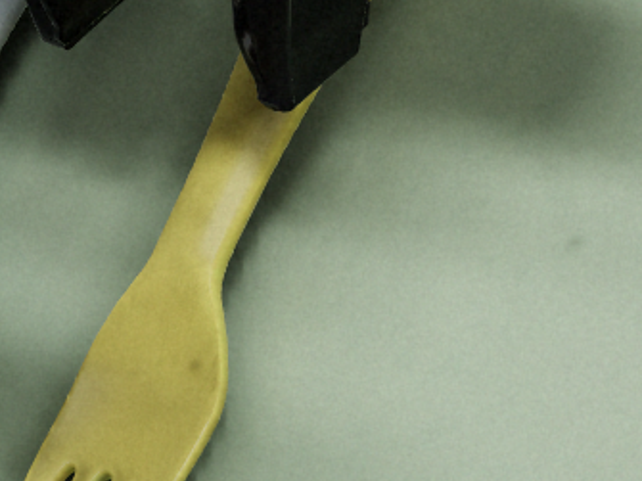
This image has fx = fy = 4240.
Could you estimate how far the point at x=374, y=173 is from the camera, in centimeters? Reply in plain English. From the viewpoint of this photo, the point at x=374, y=173 is 64.3cm away.
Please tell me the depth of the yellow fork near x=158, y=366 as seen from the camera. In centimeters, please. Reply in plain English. Measured from the camera, the yellow fork near x=158, y=366 is 64.0cm away.
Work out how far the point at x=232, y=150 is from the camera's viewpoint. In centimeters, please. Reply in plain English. The distance from the camera to the point at x=232, y=150 is 64.0cm.
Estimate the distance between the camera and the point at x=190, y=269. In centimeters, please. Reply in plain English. The depth of the point at x=190, y=269 is 63.6cm.
